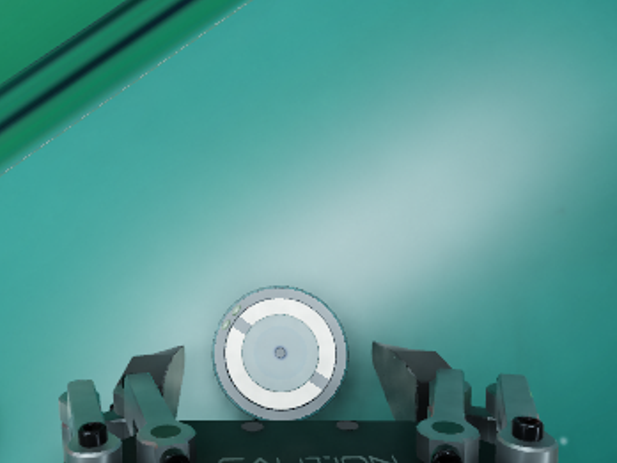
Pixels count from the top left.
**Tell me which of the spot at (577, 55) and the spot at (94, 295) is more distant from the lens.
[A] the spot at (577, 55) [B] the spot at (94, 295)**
A

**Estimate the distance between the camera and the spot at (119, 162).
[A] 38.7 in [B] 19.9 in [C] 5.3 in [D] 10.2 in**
D

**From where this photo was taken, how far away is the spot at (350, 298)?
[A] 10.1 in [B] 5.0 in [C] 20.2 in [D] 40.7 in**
A

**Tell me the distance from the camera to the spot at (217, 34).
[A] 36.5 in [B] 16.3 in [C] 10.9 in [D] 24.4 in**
C

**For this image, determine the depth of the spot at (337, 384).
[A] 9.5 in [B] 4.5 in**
A

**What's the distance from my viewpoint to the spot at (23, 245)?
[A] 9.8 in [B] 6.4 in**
A

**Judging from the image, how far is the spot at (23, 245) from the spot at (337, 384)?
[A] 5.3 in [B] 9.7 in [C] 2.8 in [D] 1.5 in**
A

